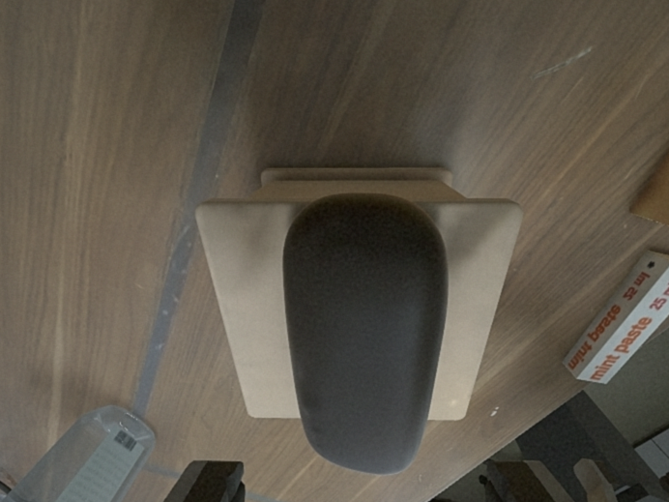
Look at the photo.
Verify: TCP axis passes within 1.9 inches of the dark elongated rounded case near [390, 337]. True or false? true
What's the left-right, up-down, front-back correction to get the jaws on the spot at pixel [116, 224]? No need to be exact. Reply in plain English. You'd move 8 inches to the left, 3 inches up and 7 inches forward.
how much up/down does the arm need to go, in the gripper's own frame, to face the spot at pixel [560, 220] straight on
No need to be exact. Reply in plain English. I'd say 3 inches up.
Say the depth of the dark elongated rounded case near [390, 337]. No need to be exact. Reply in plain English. The depth is 4 inches.
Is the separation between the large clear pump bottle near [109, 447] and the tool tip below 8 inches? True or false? false
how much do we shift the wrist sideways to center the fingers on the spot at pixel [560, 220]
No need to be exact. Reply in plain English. My estimate is 7 inches to the right.
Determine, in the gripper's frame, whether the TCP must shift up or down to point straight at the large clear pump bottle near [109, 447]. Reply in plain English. For pointing at the large clear pump bottle near [109, 447], the required vertical shift in the end effector's frame is down.
